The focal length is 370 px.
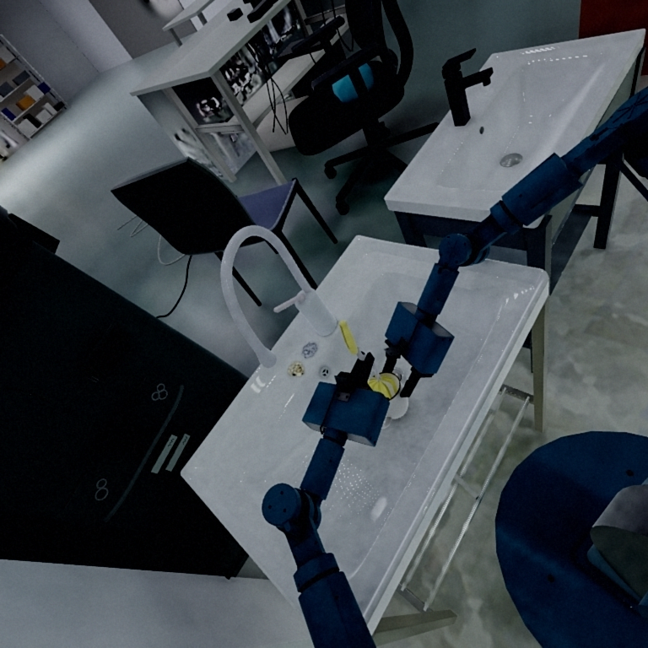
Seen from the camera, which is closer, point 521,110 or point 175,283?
point 521,110

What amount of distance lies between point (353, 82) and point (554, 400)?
1.344 m

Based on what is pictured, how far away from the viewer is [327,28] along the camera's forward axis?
1.658 meters

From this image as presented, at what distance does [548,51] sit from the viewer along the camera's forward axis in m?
1.094

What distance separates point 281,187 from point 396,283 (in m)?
0.816

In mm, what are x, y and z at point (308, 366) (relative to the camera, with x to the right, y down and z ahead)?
(-35, 97, 836)

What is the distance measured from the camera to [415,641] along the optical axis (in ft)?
3.571

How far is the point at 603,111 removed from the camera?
0.904 metres

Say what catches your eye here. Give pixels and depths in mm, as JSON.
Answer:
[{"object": "white tap", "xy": [315, 319], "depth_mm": 810}]

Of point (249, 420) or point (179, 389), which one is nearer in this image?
point (249, 420)

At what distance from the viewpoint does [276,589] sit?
1229 millimetres

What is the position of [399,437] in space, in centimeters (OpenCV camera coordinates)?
(16.3, 24.6, 79.8)

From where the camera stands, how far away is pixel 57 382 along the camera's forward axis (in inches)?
28.02

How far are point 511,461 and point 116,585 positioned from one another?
116.1cm

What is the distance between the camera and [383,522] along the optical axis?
657 millimetres

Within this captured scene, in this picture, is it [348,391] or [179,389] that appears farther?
[179,389]

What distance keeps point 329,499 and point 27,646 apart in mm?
488

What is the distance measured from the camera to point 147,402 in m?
0.874
